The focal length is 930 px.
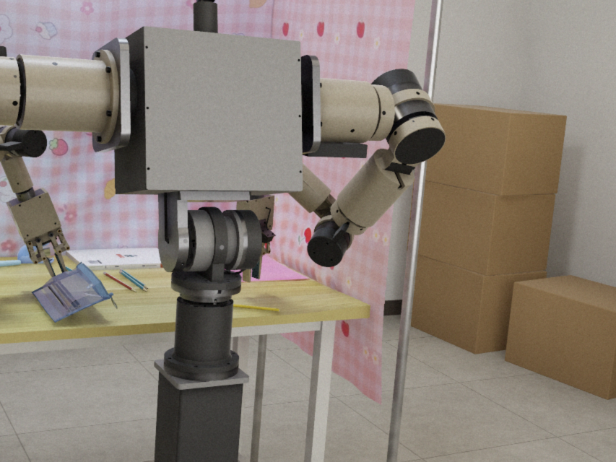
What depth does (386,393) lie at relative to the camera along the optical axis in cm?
371.9

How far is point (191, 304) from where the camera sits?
1.703m

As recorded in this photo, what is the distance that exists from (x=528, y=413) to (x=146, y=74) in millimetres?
2564

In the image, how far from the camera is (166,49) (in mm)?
1522

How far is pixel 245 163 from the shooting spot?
158.6 centimetres

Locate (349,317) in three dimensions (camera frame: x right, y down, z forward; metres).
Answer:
(0.093, 0.192, 2.065)

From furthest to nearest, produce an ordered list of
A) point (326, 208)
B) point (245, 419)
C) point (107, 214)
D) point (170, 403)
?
point (245, 419)
point (107, 214)
point (326, 208)
point (170, 403)

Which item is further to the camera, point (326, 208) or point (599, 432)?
point (599, 432)

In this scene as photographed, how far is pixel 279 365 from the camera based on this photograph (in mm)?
3956

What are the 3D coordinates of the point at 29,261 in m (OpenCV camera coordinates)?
(-0.672, 0.074, 2.259)

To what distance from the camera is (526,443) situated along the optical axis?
10.853 ft

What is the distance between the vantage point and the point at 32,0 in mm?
2228

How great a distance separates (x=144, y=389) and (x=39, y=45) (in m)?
1.680

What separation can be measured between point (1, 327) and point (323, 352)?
2.336 feet

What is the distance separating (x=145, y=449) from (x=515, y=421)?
4.586 ft

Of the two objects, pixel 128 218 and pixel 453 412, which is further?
pixel 453 412

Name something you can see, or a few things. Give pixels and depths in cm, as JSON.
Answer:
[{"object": "blue pen pouch", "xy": [83, 291], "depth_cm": 184.5}]

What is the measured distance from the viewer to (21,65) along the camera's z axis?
4.925 feet
